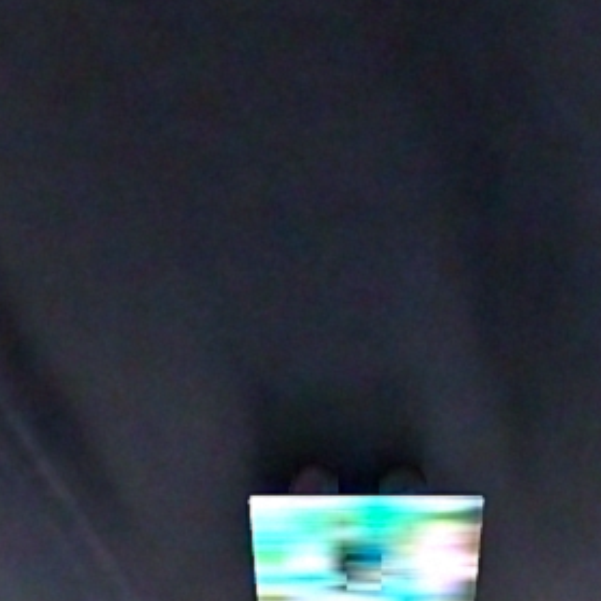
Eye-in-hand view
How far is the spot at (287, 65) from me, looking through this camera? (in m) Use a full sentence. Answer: The estimated depth of the spot at (287, 65) from the camera is 0.073 m.
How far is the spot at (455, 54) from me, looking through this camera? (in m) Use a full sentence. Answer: The estimated depth of the spot at (455, 54) from the camera is 0.069 m.
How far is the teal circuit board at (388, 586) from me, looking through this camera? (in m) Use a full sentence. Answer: The estimated depth of the teal circuit board at (388, 586) from the camera is 0.055 m.
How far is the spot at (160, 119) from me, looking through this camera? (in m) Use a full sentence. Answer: The estimated depth of the spot at (160, 119) from the camera is 0.077 m.
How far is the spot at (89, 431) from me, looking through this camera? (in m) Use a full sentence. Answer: The estimated depth of the spot at (89, 431) from the camera is 0.085 m.
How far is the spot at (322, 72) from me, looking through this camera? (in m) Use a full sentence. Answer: The estimated depth of the spot at (322, 72) from the camera is 0.072 m.
